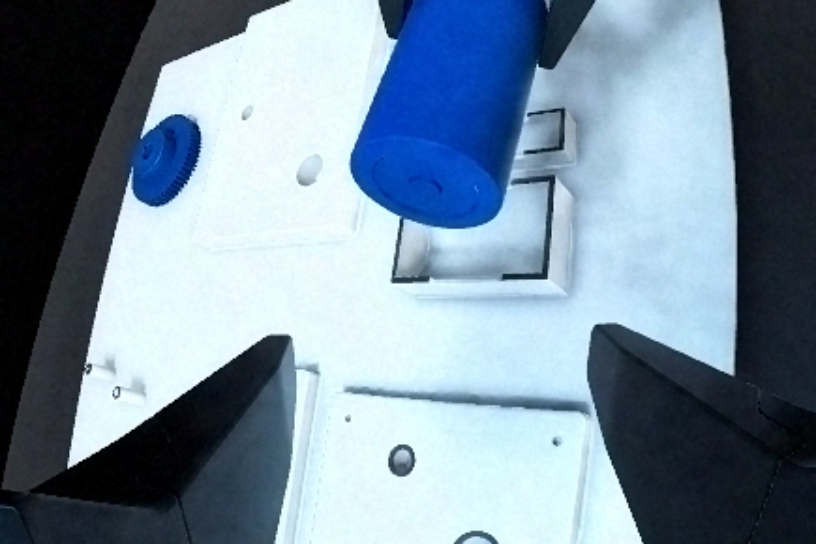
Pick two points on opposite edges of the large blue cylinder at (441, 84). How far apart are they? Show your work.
Actual size ≈ 3.1 cm
Opposite edges: (388, 63), (524, 117)
Size in the image = √((524 - 388)² + (117 - 63)²) = 146 px
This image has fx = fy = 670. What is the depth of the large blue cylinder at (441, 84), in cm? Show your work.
Distance from the camera = focal length × actual size / size in the image = 670 × 3.1 / 146 = 14.2 cm
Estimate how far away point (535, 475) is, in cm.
21.9
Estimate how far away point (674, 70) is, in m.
0.24
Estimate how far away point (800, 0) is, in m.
0.22
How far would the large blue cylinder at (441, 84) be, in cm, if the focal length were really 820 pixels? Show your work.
Distance from the camera = focal length × actual size / size in the image = 820 × 3.1 / 146 = 17.4 cm
